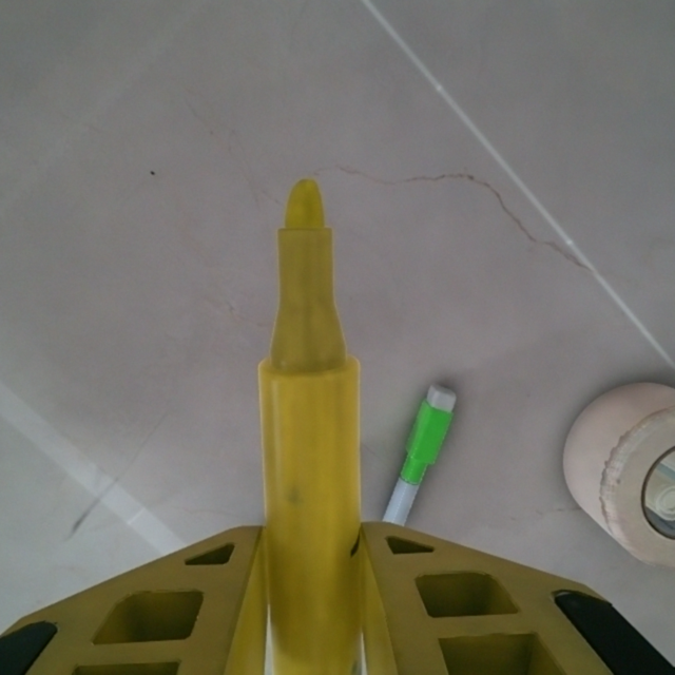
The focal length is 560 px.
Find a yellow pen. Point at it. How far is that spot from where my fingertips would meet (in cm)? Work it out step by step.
Where the fingertips would meet: at (314, 539), depth ≈ 9.8 cm
Yellow pen: at (320, 533), depth ≈ 8.3 cm
Forward = object depth − fingertip depth = 8.3 − 9.8 = -1.5 cm
Right of the fingertips ≈ 0.1 cm
Down from the fingertips ≈ -0.6 cm
Straight-line distance = √(forward² + right² + down²) = √((-1.5)² + 0.1² + (-0.6)²) = 1.6 cm
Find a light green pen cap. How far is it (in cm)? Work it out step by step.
Location: (420, 445)
Edge pixels: (409, 481), (445, 388)
Size in pixels = √((445 − 409)² + (481 − 388)²) = 100 px
Real size ≈ 4.4 cm
Distance = focal length × real size / size in pixels = 560 × 4.4 / 100 = 24.6 cm
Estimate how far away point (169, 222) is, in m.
0.229
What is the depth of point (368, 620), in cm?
8.1
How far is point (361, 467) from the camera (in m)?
0.253
